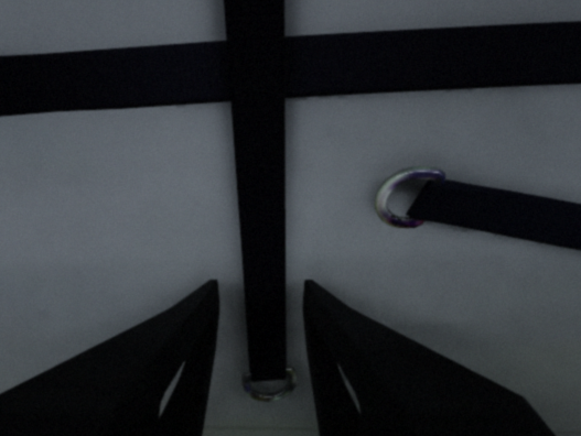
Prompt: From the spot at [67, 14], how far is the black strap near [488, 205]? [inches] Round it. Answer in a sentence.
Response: The real-world distance between the spot at [67, 14] and the black strap near [488, 205] is approximately 6 inches.

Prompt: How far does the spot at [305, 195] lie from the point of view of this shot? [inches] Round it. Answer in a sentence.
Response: Relative to the camera, the spot at [305, 195] sits at a depth of 4 inches.

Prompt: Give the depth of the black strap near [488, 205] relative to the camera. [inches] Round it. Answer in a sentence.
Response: The range from the camera to the black strap near [488, 205] is 4 inches.

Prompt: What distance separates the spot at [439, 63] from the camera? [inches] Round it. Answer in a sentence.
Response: As far as I can tell, the spot at [439, 63] is 4 inches from the camera.

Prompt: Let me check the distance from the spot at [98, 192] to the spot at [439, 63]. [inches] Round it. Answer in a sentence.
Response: The segment joining the spot at [98, 192] and the spot at [439, 63] has a length of 5 inches.

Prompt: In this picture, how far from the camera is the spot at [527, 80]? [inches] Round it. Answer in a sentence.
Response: The z-distance from the camera to the spot at [527, 80] is 4 inches.

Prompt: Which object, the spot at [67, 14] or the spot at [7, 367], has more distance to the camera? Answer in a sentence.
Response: Between the spot at [67, 14] and the spot at [7, 367], the greater distance from the camera belongs to the spot at [7, 367].

